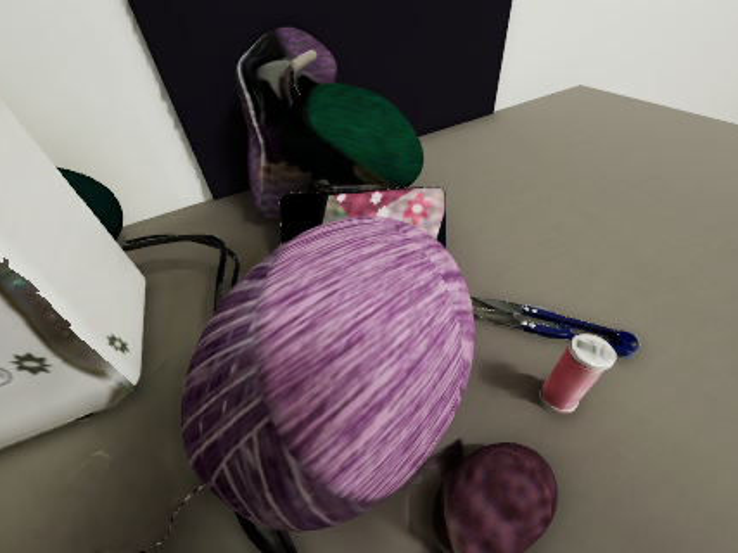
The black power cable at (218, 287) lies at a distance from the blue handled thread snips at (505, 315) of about 22 cm.
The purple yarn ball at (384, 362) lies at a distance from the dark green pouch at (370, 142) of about 23 cm.
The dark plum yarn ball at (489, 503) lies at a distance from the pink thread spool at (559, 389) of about 8 cm.
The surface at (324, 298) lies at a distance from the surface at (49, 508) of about 22 cm.
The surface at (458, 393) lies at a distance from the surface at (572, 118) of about 54 cm.
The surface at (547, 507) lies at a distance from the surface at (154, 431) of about 24 cm.
